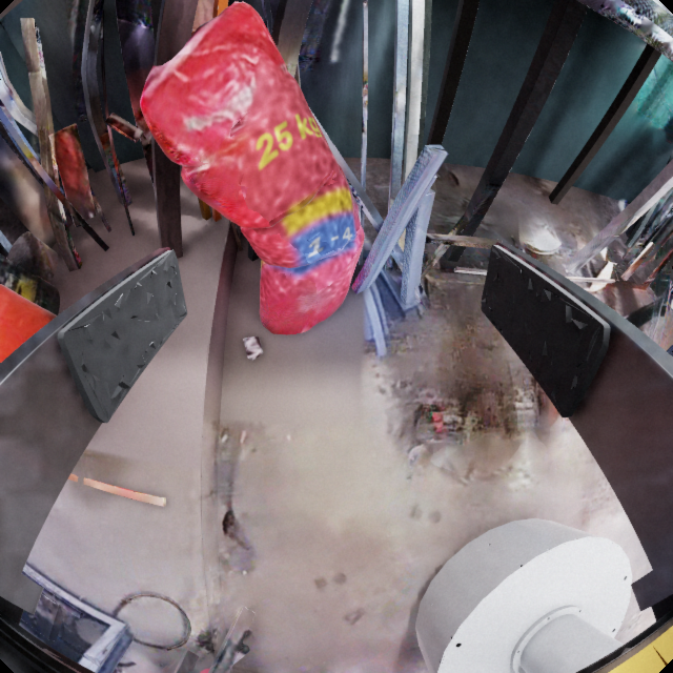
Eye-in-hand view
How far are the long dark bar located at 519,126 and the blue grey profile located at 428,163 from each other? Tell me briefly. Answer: Best guess: 197 millimeters.
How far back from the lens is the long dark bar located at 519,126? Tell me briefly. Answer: That's 413 millimeters.
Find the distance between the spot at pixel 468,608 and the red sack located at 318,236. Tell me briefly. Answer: Somewhere around 739 millimeters.
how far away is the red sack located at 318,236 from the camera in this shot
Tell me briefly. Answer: Looks like 539 millimeters.
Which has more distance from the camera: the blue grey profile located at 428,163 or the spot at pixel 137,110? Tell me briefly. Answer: I'd go with the spot at pixel 137,110.
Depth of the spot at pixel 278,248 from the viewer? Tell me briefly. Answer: Close to 540 millimeters.
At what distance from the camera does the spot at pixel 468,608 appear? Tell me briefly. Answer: 405 millimeters from the camera.
